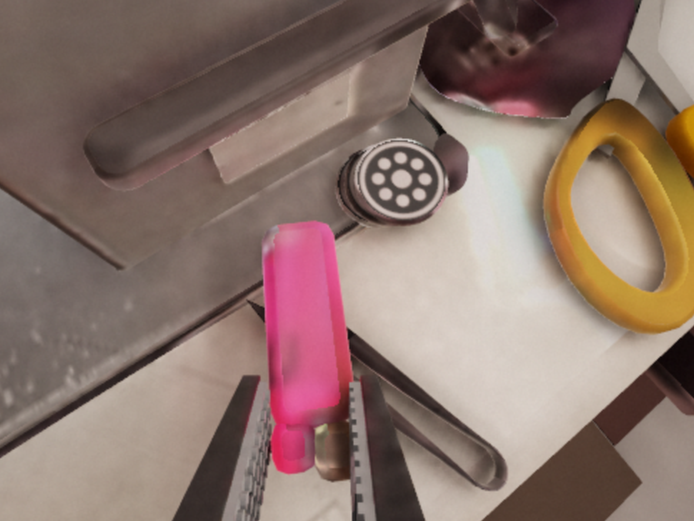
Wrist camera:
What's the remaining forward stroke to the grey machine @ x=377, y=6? Approx. 0.02m.
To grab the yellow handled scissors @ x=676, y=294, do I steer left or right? right
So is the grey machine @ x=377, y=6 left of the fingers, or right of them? Easy: right.
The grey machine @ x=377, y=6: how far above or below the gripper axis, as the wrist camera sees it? Around 0.11m up, I think.
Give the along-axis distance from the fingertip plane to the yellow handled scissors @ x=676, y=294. 0.05m more.
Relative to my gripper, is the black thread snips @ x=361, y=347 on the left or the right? Right, judging by the image.
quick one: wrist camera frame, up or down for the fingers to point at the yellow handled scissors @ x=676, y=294 Up, toward the yellow handled scissors @ x=676, y=294.
